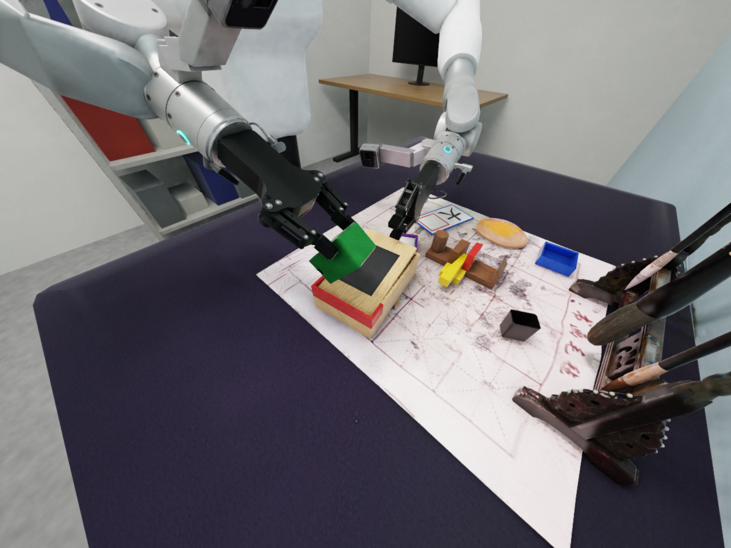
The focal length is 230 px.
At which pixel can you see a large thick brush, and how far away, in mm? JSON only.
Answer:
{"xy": [641, 313], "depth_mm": 232}

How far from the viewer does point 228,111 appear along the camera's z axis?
0.714 feet

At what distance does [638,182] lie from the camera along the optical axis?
110.0cm

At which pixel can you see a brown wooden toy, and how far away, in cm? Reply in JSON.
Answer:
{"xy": [437, 246], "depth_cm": 43.7}

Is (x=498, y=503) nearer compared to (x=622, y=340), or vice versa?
(x=498, y=503)

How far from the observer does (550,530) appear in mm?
210

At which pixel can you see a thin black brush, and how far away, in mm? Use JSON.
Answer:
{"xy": [710, 345], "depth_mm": 158}

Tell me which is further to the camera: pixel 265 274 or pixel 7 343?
pixel 7 343

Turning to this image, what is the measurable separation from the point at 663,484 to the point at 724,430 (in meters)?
0.116

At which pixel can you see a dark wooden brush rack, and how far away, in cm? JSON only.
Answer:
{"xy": [622, 414], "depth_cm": 19.6}

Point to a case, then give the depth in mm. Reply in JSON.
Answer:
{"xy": [338, 305], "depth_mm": 323}

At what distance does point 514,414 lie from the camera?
275 mm

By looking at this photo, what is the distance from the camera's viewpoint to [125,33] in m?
0.190

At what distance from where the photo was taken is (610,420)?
8.13 inches

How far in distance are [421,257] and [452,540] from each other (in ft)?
1.229

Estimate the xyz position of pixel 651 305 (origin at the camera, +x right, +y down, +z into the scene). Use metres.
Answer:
(0.279, 0.030, 0.223)

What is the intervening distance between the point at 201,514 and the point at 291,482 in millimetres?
82

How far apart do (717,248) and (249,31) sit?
91.9 centimetres

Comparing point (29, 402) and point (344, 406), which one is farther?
point (29, 402)

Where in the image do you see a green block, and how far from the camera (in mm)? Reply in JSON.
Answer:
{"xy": [356, 243], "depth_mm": 238}

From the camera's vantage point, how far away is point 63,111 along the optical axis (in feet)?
3.309

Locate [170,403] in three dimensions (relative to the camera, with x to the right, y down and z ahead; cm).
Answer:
(-23.2, 15.5, 27.4)

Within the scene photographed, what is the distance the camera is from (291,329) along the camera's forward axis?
1.133 feet
